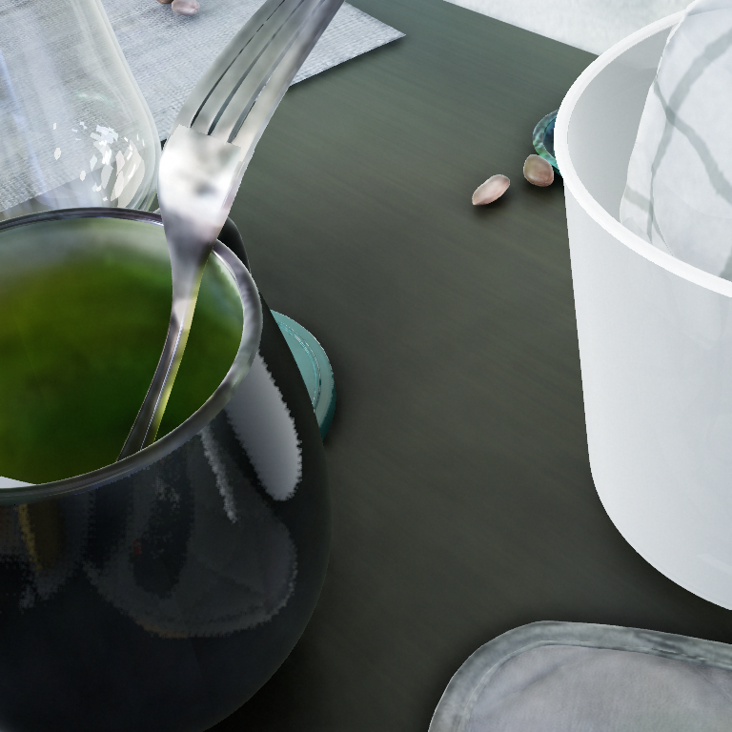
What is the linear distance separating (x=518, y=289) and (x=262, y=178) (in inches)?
4.76

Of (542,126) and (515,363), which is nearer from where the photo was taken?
(515,363)

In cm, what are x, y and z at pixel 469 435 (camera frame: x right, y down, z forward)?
(3.2, 2.1, 34.5)

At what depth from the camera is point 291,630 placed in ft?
0.824

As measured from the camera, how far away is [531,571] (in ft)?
1.012

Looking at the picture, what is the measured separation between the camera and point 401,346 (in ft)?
1.232

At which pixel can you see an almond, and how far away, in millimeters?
(487, 190), 425 millimeters

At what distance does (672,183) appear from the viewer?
0.276m

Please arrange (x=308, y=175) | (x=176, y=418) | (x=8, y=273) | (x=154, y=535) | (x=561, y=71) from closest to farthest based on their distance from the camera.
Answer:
(x=154, y=535) < (x=8, y=273) < (x=176, y=418) < (x=308, y=175) < (x=561, y=71)

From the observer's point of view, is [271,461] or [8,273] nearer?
[271,461]

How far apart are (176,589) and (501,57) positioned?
355mm

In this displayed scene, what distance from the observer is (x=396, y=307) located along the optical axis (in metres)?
0.390

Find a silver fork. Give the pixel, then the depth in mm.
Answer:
(195, 173), 237 mm

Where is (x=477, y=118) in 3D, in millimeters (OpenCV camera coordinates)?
(47, -104, 471)

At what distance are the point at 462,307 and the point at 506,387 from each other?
0.134 ft

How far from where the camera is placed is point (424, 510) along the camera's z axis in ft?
1.069

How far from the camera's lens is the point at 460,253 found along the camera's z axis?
408 mm

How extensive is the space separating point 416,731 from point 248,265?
0.131 m

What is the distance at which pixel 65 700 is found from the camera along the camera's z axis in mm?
226
